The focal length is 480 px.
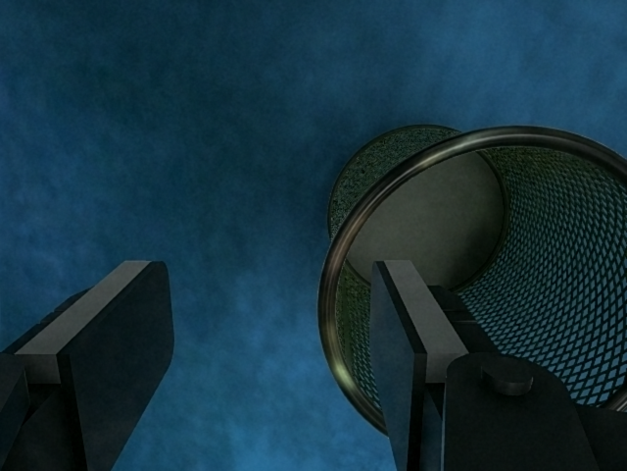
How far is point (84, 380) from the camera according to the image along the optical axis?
61 mm

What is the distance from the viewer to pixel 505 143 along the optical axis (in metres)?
0.103

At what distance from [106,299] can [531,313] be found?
145 millimetres

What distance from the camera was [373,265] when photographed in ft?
0.300

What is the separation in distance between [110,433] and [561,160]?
12.1 cm

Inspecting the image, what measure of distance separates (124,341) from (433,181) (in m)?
0.157

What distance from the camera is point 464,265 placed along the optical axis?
212mm

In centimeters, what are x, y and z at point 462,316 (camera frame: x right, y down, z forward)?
(2.4, 1.3, 7.6)

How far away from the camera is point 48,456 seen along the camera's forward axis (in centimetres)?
5.6

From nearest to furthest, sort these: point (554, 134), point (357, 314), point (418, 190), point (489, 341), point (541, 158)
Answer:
point (489, 341), point (554, 134), point (541, 158), point (357, 314), point (418, 190)

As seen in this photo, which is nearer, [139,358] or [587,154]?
[139,358]

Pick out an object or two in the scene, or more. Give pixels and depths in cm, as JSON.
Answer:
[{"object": "black mesh pen holder", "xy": [422, 168], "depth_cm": 10.5}]

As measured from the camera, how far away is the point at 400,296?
0.241 ft

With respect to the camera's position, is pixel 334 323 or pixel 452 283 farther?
pixel 452 283

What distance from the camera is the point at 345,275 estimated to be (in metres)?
0.197

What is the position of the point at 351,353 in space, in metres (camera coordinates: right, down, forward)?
(0.011, 0.034, 0.137)

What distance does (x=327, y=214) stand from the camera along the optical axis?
20.7cm

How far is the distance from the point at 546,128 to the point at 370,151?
0.280 ft
